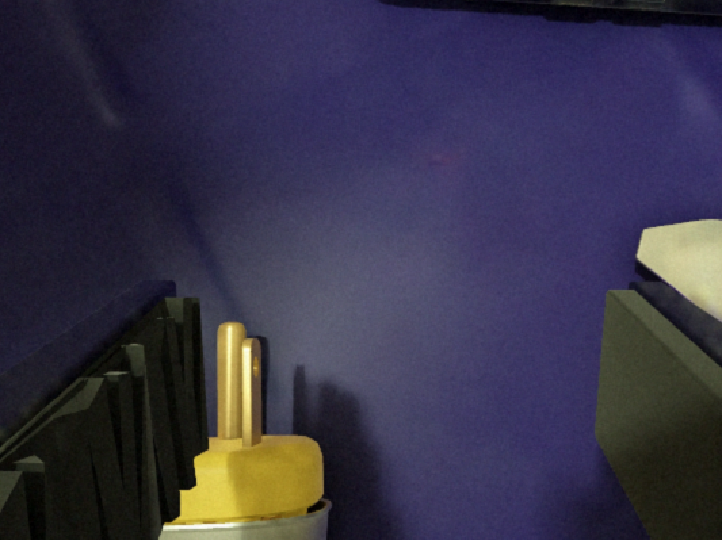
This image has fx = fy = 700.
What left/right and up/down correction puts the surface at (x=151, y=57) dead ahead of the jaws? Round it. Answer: left by 5 cm / up by 4 cm
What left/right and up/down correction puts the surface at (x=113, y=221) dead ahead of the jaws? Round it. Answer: left by 6 cm / up by 1 cm
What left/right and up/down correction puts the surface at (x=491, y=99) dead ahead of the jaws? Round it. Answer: right by 2 cm / up by 3 cm
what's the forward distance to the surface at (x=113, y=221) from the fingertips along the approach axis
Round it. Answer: about 6 cm
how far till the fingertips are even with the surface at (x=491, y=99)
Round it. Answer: about 7 cm
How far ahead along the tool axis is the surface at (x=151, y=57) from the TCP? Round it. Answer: about 8 cm
